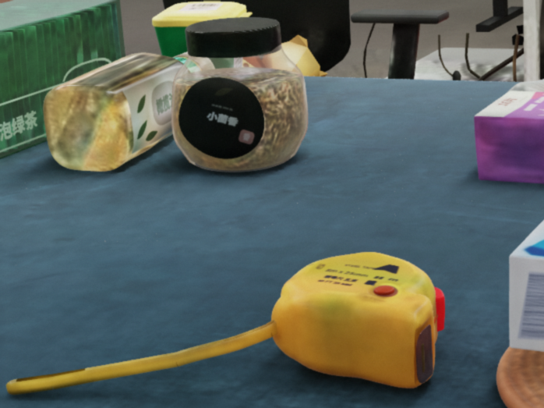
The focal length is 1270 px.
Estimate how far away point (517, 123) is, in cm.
80.8
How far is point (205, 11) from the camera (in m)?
1.114
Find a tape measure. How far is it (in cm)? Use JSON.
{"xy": [400, 326], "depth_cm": 52.1}
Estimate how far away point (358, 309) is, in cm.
53.0
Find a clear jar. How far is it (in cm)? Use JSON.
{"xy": [231, 107], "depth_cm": 84.8}
